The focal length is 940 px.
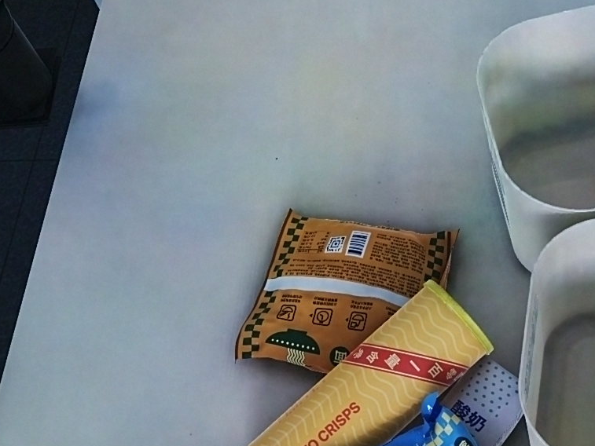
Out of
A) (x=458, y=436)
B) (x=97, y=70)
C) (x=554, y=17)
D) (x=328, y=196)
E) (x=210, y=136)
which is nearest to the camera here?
(x=458, y=436)

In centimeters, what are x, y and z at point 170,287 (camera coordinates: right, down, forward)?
(-11.2, 5.7, 83.0)

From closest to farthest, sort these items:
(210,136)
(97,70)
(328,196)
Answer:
(328,196) < (210,136) < (97,70)

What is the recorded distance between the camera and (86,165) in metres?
0.916

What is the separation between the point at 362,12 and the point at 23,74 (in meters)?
0.335

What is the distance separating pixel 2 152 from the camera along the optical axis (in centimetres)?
193.7

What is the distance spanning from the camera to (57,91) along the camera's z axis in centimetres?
199.2

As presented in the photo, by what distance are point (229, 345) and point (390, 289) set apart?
5.79 inches

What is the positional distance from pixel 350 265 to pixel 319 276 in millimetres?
27

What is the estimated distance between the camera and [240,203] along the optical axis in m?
0.859

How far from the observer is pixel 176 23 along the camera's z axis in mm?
987

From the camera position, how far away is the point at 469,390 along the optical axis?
26.82 inches

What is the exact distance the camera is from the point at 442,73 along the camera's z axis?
2.917 ft

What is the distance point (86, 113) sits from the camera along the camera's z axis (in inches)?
37.34

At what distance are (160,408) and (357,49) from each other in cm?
39.5

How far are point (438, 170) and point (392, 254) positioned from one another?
114 mm

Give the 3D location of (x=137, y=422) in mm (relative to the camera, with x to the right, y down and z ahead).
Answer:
(-131, 163, 773)

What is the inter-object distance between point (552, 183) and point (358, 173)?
0.564 ft

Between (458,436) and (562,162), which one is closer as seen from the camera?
(458,436)

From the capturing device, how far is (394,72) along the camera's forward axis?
0.900 meters

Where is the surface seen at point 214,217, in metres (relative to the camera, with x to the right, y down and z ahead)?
(-0.075, -0.005, 0.858)

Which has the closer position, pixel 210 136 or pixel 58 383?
pixel 58 383
